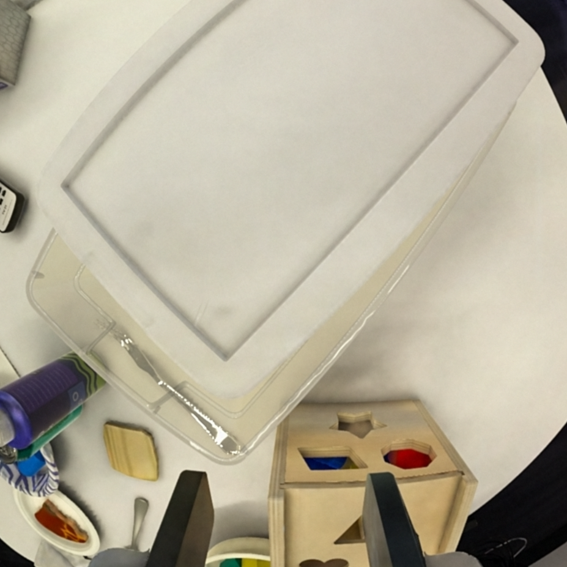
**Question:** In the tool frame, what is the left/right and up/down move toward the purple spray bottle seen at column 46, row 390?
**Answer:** 0.202 m to the left and 0.071 m down

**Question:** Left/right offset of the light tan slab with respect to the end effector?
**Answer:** 0.187 m to the left

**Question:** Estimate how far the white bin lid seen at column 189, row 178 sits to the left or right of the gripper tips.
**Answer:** 0.059 m to the left

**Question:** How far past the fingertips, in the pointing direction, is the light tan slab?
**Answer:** 0.218 m

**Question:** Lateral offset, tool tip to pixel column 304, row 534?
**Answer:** 0.008 m to the right

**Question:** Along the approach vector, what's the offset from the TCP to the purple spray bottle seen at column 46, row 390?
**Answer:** 0.140 m

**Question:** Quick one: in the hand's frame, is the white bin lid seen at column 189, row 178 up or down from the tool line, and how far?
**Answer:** 0.088 m up

